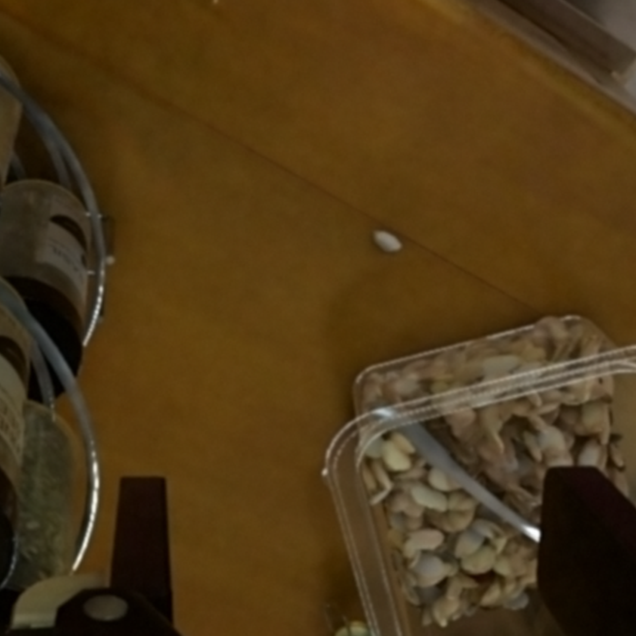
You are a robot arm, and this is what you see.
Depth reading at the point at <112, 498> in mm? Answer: 523 mm.
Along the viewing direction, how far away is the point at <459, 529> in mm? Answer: 504 mm.
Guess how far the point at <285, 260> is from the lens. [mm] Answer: 470 mm.
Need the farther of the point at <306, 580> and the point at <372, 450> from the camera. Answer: The point at <306, 580>.
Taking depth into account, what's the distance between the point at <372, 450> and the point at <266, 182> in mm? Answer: 118 mm.
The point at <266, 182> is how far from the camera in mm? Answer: 451 mm.
